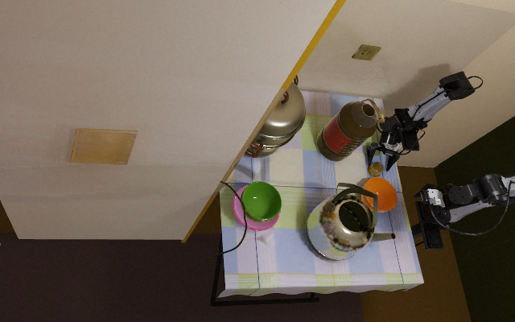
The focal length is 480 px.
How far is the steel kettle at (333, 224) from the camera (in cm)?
176.4
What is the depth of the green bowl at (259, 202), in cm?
180.0
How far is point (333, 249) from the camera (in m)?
1.724
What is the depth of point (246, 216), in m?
1.725
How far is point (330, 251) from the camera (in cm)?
174.3
